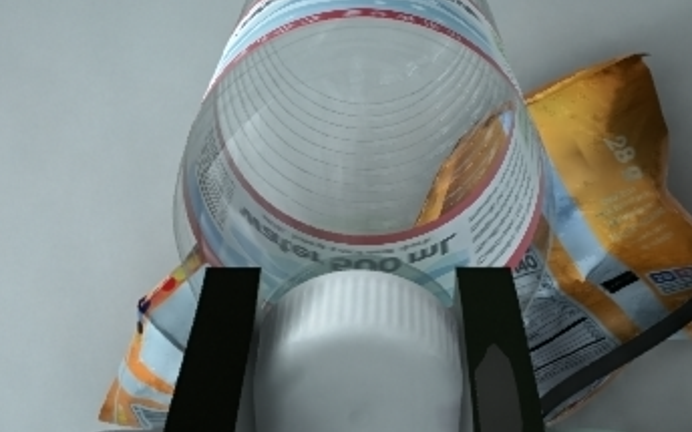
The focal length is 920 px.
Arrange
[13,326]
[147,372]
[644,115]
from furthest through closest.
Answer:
1. [13,326]
2. [147,372]
3. [644,115]

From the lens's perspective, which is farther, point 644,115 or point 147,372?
point 147,372

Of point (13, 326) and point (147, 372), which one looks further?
point (13, 326)

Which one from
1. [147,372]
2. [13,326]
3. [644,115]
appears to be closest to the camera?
[644,115]

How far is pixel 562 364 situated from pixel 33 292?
216 millimetres

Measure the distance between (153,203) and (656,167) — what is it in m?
0.187

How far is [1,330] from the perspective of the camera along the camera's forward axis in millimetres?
388

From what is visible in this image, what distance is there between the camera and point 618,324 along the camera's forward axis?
1.145 ft

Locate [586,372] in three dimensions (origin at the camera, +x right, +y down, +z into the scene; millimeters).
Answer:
(91, 59, 348)

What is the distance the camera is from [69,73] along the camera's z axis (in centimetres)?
33.6

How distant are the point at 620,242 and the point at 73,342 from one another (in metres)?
0.227

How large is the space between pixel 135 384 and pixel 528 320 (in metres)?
0.147

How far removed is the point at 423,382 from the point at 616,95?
219 millimetres

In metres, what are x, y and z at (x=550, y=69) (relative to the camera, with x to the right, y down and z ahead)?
(0.074, -0.053, 0.335)

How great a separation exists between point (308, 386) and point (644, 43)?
26.2 centimetres

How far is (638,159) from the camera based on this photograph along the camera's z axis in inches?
12.11

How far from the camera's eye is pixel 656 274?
0.327 metres

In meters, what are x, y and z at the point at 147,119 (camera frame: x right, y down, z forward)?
(-0.073, -0.036, 0.344)

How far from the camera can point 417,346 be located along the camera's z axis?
104 millimetres

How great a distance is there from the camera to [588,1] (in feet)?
1.059

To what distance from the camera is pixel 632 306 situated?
0.343 metres

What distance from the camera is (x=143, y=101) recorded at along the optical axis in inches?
13.41
